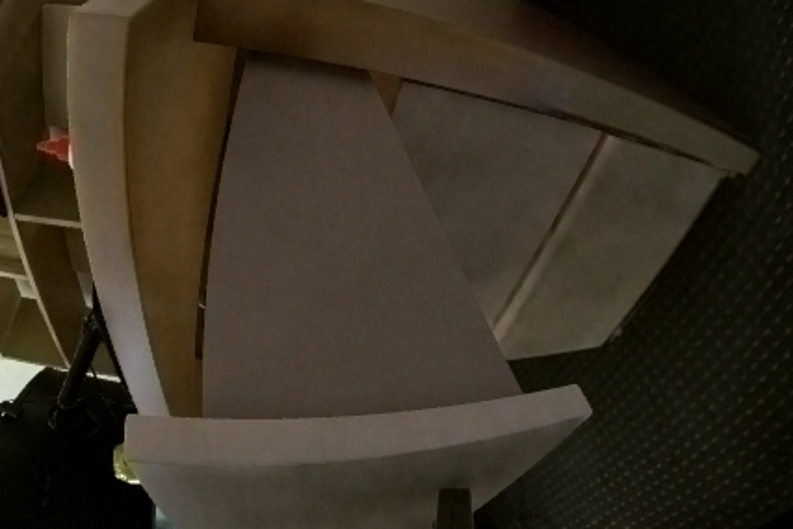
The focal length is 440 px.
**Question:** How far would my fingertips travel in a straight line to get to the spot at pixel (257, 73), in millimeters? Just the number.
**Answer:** 268

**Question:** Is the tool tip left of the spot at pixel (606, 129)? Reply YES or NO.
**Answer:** YES

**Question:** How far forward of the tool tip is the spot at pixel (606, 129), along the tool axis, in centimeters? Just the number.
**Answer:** 27.2

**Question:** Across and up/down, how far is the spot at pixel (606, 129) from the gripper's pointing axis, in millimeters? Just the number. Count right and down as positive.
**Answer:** 153, -225

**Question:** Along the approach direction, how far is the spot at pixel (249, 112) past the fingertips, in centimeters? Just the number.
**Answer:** 6.1

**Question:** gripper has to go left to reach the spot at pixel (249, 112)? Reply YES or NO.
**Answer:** YES

